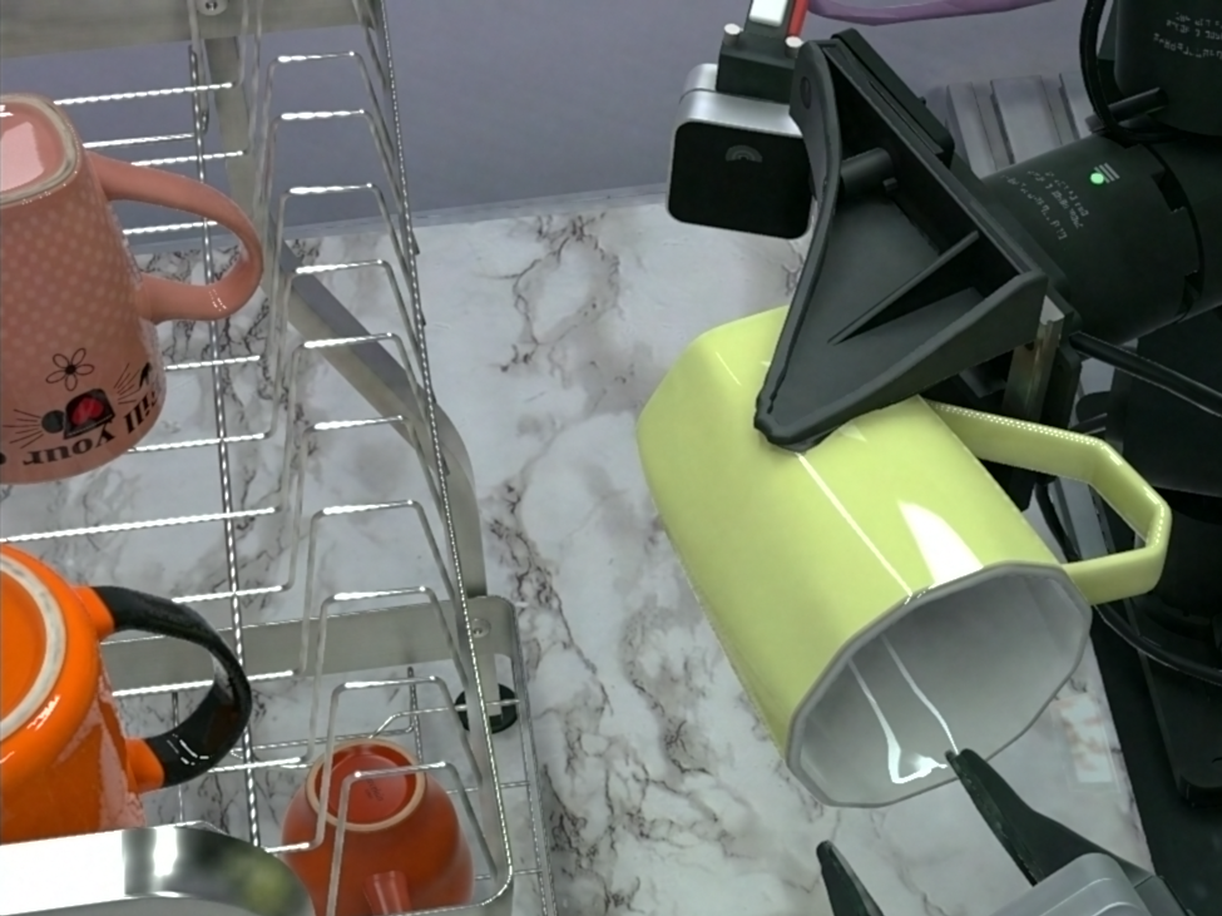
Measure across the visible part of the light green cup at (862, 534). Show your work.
Real span ≈ 12.7 cm
Opposite edges: (671, 367), (1051, 700)
Span in the image = √((1051 − 671)² + (700 − 367)²) = 505 px
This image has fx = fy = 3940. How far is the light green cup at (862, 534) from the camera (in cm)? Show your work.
Depth = focal length × real span / span in the image = 3940 × 12.7 / 505 = 99.1 cm
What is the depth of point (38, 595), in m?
0.889
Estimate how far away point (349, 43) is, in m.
1.608
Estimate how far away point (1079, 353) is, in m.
1.057
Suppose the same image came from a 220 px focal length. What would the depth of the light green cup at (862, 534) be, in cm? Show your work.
Depth = focal length × real span / span in the image = 220 × 12.7 / 505 = 5.5 cm
